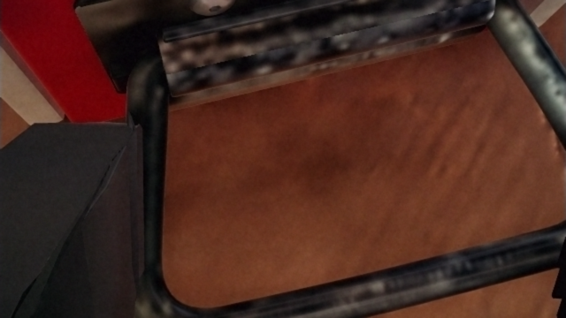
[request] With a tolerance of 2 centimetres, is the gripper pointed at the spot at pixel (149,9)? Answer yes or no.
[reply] No.
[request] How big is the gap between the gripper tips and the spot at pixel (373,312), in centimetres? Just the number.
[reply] 5
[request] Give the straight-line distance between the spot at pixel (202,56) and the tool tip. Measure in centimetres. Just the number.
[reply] 6
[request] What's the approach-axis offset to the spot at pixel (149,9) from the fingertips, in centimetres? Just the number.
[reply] 5
